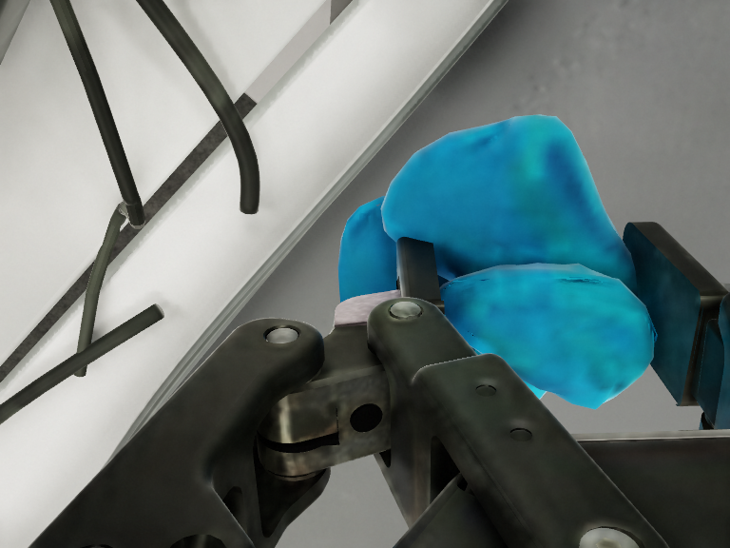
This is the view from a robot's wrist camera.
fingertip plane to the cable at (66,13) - 51 millimeters
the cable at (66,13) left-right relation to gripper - left
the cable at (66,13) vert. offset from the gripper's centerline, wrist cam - 47 millimeters up
